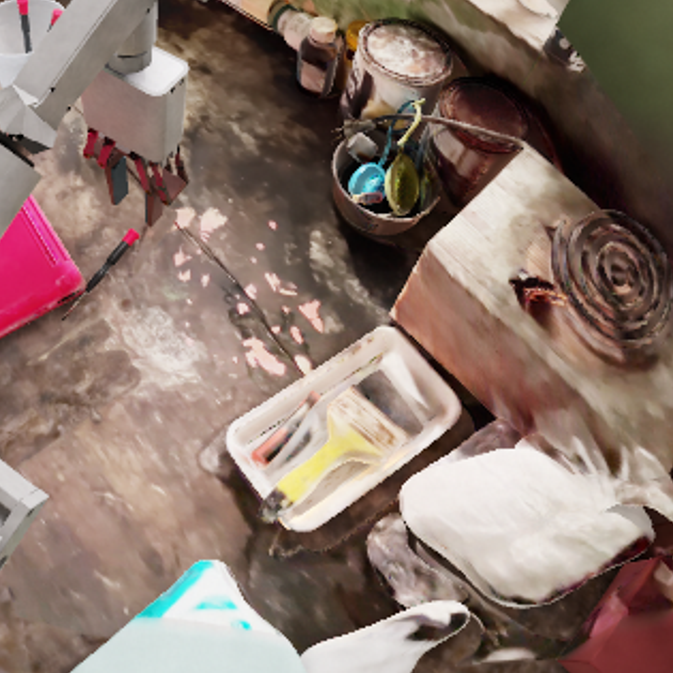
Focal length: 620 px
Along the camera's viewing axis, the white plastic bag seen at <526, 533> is 544 mm out.
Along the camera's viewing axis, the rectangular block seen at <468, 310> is 563 mm out.
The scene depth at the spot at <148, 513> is 534 mm.
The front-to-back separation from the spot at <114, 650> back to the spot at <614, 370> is 90 mm.
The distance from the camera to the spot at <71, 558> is 499 mm.
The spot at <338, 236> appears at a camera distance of 694 mm.
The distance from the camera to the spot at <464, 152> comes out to 628 mm.
